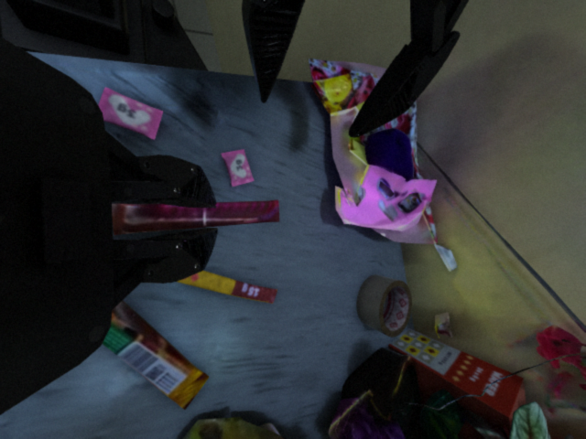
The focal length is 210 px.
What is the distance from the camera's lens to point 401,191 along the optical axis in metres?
0.34

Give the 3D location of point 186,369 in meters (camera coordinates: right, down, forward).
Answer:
(-0.108, 0.153, 0.215)

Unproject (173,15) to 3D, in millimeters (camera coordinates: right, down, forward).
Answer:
(-321, -550, 571)

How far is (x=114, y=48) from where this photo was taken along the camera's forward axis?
506 millimetres

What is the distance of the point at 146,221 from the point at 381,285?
0.34 m

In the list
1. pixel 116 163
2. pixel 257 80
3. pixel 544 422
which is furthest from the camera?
pixel 544 422

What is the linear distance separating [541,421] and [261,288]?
292mm

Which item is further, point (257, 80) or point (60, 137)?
point (257, 80)

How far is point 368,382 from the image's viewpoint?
1.095ft

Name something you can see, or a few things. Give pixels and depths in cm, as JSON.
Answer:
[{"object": "magenta snack packet", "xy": [121, 220], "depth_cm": 15.9}, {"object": "pink wrapped candy", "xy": [124, 112], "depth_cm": 19.4}, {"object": "packing tape roll", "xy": [370, 302], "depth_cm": 34.6}, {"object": "pink paper", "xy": [376, 208], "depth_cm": 32.7}]

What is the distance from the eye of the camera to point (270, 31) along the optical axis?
126 millimetres

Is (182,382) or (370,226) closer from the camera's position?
(182,382)

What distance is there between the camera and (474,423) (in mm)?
297

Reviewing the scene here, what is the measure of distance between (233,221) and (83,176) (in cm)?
13.8

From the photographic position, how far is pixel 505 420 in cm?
28.0

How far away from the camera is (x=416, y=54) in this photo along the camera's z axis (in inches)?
6.50

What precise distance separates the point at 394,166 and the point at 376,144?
1.65 inches

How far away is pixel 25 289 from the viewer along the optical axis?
4.7 centimetres
